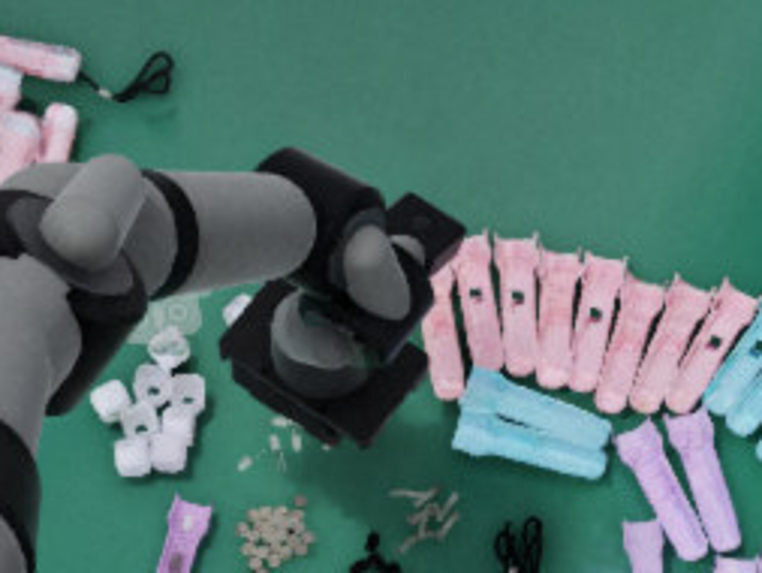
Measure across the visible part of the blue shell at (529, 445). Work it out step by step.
Actual span: about 8.8 cm
Edge pixels: (458, 427), (605, 464)
Span in pixels = sqrt((605 - 458)^2 + (464 - 427)^2) = 152 px
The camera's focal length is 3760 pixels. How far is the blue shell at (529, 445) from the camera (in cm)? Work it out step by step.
Distance = focal length * actual span / span in pixels = 3760 * 8.8 / 152 = 217.7 cm
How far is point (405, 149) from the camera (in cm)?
226.2
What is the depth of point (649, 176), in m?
2.272
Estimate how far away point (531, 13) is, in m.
2.305
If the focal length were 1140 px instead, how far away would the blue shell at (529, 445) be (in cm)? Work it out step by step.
Distance = focal length * actual span / span in pixels = 1140 * 8.8 / 152 = 66.0 cm
